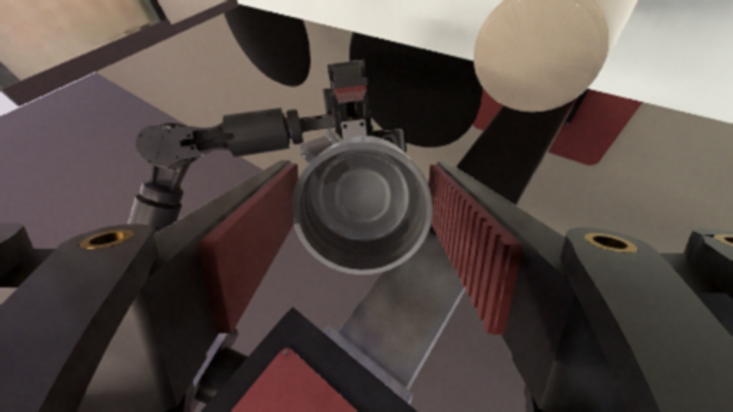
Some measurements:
Operator: Please compute the straight-line distance between the grey lid at 355,200 and the surface at 176,318. Answer in millimetres. Just the number.
Robot: 96
Operator: Depth order question: does the surface at 139,253 come after the surface at 133,215 going away from the camera?
Robot: nope
Operator: How far does the camera sit from the surface at 176,318? Answer in millimetres. Just the number.
Robot: 48
Operator: Is the surface at 617,326 nearer the camera than the grey lid at 355,200, or is it the reverse?
Robot: surface at 617,326
Operator: farther from camera: the surface at 202,374 or the surface at 232,303?
Robot: surface at 202,374
Operator: Checking: how far is the surface at 445,195 from my camera right now? Answer in millimetres. Just the number.
Robot: 94
Operator: Any idea how far the surface at 202,374 is from the surface at 133,215? Answer in millimetres. Just the number.
Robot: 301
Operator: what's the real distance the surface at 445,195 to the surface at 232,303
Answer in millimetres. Just the number.
Robot: 67
